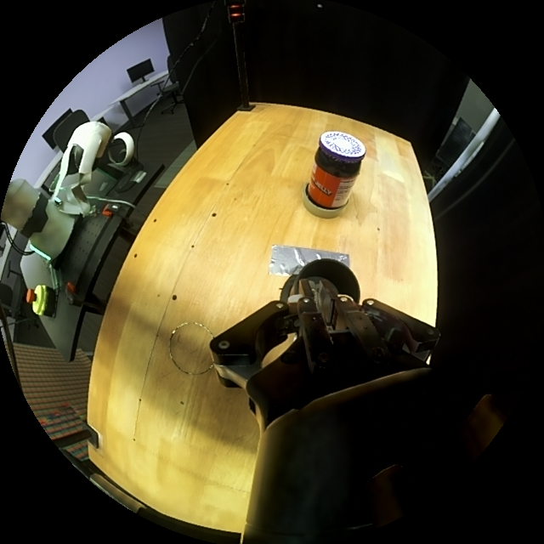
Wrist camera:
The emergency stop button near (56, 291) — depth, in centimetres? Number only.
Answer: 29.0
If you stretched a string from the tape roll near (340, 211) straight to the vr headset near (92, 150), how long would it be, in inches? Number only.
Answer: 21.4
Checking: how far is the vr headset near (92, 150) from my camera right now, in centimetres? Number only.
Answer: 22.3
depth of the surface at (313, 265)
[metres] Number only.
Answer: 0.227
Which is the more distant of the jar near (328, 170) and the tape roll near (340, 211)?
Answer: tape roll
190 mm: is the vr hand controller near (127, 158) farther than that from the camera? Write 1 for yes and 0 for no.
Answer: 1
